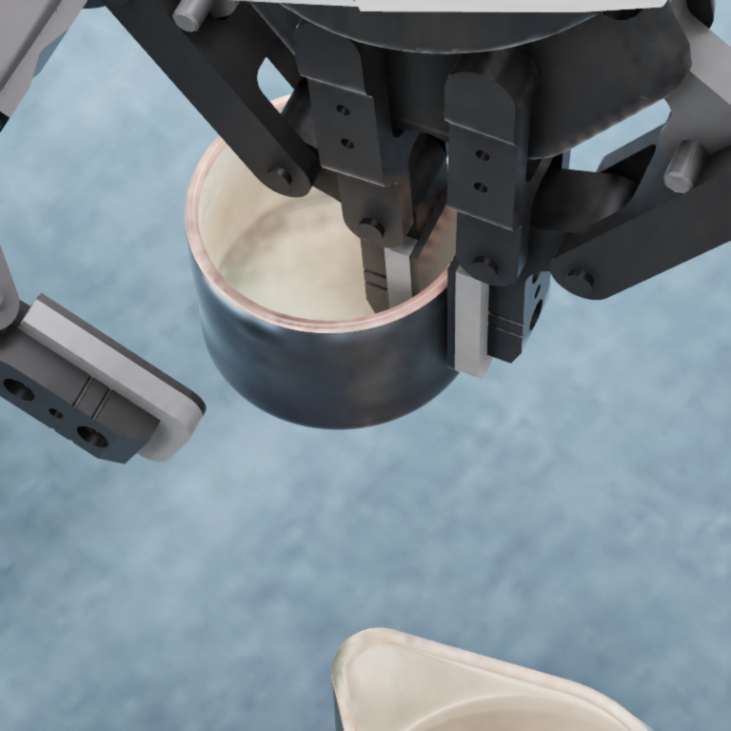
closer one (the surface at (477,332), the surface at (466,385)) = The surface at (477,332).
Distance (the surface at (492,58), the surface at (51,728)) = 24.9 cm.
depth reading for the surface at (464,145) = 40.2 cm.
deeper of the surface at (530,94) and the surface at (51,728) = The surface at (51,728).
